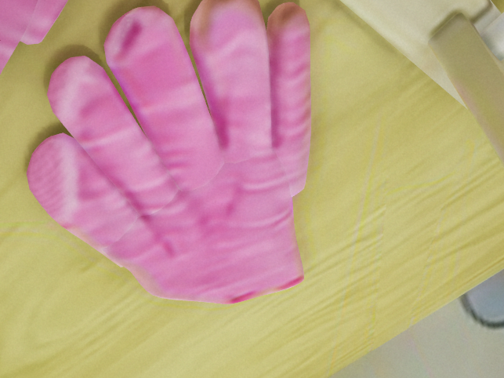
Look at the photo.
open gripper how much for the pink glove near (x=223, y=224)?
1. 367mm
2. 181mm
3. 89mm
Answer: 3
